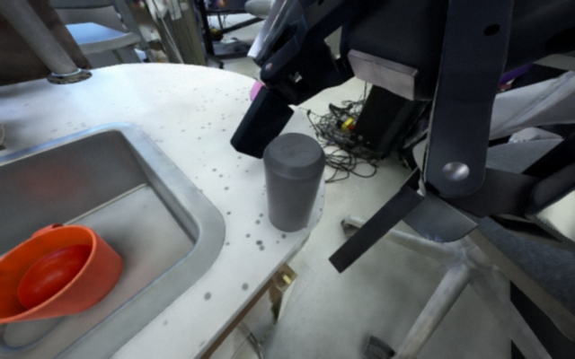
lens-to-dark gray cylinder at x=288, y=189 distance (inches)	3
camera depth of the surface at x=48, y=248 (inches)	5
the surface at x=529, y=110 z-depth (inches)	9
